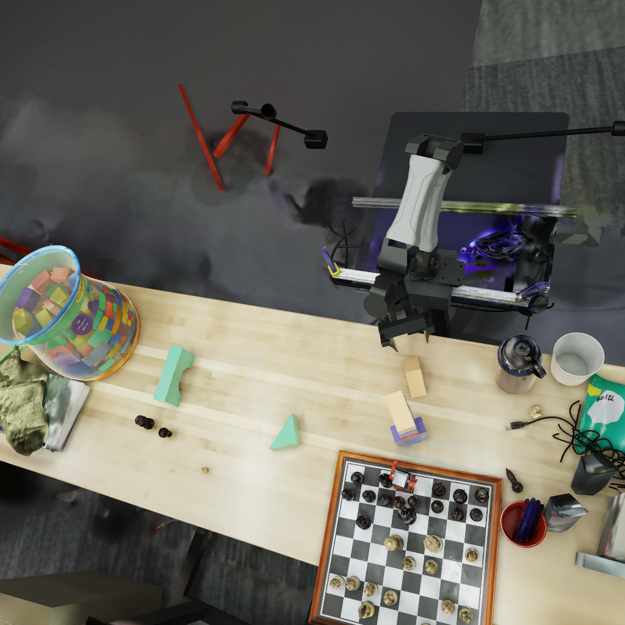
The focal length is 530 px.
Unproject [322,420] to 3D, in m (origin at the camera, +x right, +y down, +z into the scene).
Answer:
(0.025, 0.273, 1.347)

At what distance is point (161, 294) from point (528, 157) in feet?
3.90

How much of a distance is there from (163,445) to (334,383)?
49.0cm

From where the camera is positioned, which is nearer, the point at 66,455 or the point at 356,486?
the point at 356,486

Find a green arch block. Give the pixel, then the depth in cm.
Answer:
[175,364], 143.3 cm

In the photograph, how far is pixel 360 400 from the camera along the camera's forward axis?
52.82 inches

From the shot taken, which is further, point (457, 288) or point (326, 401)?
point (457, 288)

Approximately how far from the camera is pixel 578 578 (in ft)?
3.56

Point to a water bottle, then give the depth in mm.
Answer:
[521, 382], 1144 mm

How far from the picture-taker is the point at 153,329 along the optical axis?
5.195 feet

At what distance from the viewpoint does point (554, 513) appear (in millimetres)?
995

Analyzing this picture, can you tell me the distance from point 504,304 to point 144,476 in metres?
1.07

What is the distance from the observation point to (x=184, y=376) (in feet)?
4.92

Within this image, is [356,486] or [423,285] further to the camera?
[423,285]

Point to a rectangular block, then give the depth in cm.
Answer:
(415, 368), 128.8 cm

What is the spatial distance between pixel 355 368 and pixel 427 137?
583mm

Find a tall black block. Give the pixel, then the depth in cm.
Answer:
(596,472), 99.6 cm

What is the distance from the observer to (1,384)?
1555 mm

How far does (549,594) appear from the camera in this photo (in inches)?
42.85

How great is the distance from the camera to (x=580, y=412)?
1200 mm

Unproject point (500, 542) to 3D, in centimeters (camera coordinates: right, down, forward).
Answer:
(40.3, 49.3, 114.5)
